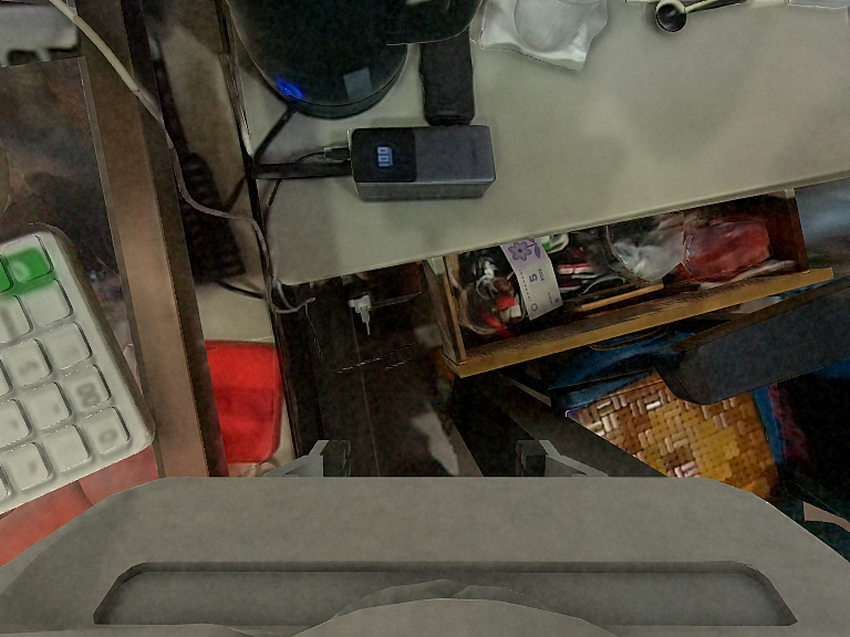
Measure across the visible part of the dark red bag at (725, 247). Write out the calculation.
True span ~ 6.8 cm
Opposite edges: (722, 223), (729, 270)
Span in pixels = sqrt((729 - 722)**2 + (270 - 223)**2) = 48 px
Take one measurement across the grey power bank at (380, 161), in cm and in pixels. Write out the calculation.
True span ~ 22.0 cm
Opposite edges: (252, 165), (493, 159)
Span in pixels = sqrt((493 - 252)**2 + (165 - 159)**2) = 241 px
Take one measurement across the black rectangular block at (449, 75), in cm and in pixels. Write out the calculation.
True span ~ 5.1 cm
Opposite edges: (422, 78), (472, 74)
Span in pixels = sqrt((472 - 422)**2 + (78 - 74)**2) = 50 px
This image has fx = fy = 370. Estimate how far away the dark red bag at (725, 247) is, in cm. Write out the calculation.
Distance from the camera = focal length * true span / span in pixels = 370 * 6.8 / 48 = 52.4 cm
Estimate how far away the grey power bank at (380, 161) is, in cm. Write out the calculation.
Distance from the camera = focal length * true span / span in pixels = 370 * 22.0 / 241 = 33.8 cm
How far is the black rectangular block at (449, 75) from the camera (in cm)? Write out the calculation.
Distance from the camera = focal length * true span / span in pixels = 370 * 5.1 / 50 = 37.7 cm
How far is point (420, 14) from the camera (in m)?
0.28
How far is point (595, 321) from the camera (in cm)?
51.4
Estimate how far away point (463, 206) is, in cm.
37.8
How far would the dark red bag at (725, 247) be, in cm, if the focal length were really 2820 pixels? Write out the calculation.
Distance from the camera = focal length * true span / span in pixels = 2820 * 6.8 / 48 = 399.5 cm
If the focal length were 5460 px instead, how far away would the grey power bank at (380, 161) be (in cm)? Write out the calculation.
Distance from the camera = focal length * true span / span in pixels = 5460 * 22.0 / 241 = 498.4 cm
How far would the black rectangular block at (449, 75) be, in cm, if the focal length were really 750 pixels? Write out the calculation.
Distance from the camera = focal length * true span / span in pixels = 750 * 5.1 / 50 = 76.5 cm
